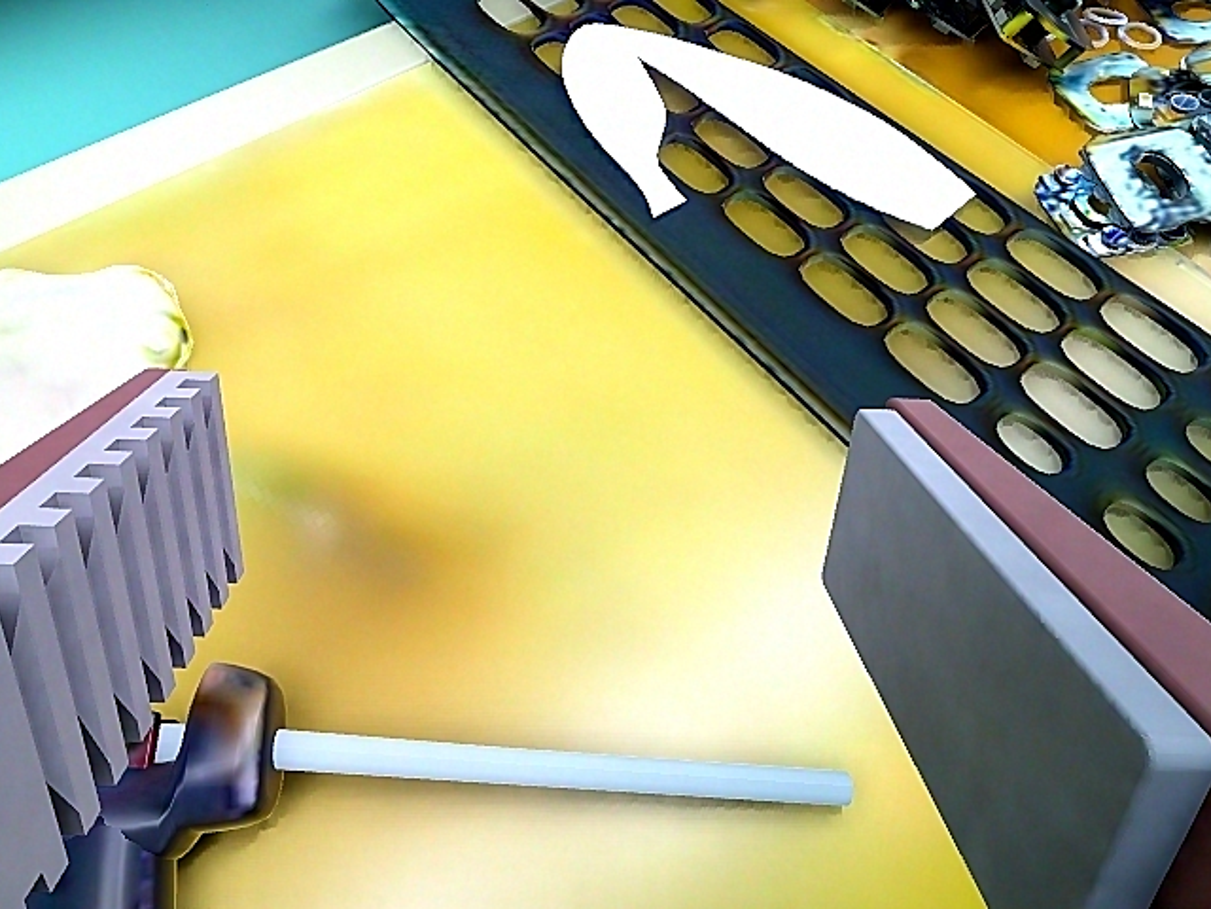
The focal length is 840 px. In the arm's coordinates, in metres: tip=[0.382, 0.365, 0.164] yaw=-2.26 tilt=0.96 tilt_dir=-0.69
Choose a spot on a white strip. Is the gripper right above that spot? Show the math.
White strip: pixel (833, 139)
Going straight down, the gripper lands at: (527, 767)
Gap right in the image ≈ 0.109 m
Gap up in the image ≈ 0.236 m
Image right, in the arm's axes = (cos(yaw), sin(yaw)) = (cos(-2.26), sin(-2.26)) = (-0.636, -0.772)
Image up, in the arm's axes = (-sin(yaw), cos(yaw)) = (0.772, -0.636)
Move = gap right * image right + gap up * image up = 0.109 * (-0.636, -0.772) + 0.236 * (0.772, -0.636) = (0.113, -0.234) m
Target = tip + move = (0.382, 0.365) + (0.113, -0.234) = (0.495, 0.131) m
Length of the move = sqrt(0.113^2 + (-0.234)^2) = 0.260 m
Lined up (within 0.02 m)? 0.260 >= 0.02, so no
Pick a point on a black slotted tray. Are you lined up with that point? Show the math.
Black slotted tray: pixel (814, 358)
Going straight down, the gripper lands at: (527, 767)
Gap right in the image ≈ 0.089 m
Gap up in the image ≈ 0.133 m
Image right, in the arm's axes = (cos(yaw), sin(yaw)) = (cos(-2.26), sin(-2.26)) = (-0.636, -0.772)
Image up, in the arm's axes = (-sin(yaw), cos(yaw)) = (0.772, -0.636)
Move = gap right * image right + gap up * image up = 0.089 * (-0.636, -0.772) + 0.133 * (0.772, -0.636) = (0.046, -0.153) m
Target = tip + move = (0.382, 0.365) + (0.046, -0.153) = (0.428, 0.212) m
Length of the move = sqrt(0.046^2 + (-0.153)^2) = 0.160 m
Lined up (within 0.02 m)? 0.160 >= 0.02, so no
